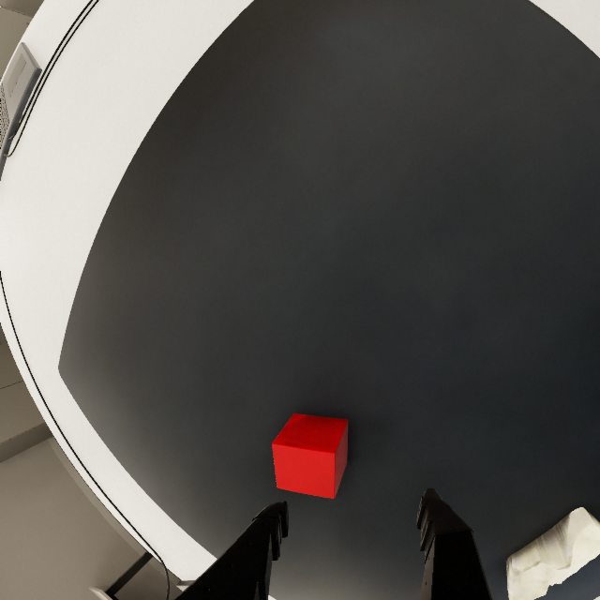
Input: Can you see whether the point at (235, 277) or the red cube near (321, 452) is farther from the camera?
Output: The point at (235, 277)
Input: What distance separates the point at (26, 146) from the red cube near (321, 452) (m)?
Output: 0.472 m
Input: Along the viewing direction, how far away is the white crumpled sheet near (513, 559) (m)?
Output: 0.112 m
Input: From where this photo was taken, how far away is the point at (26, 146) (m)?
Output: 0.237 m
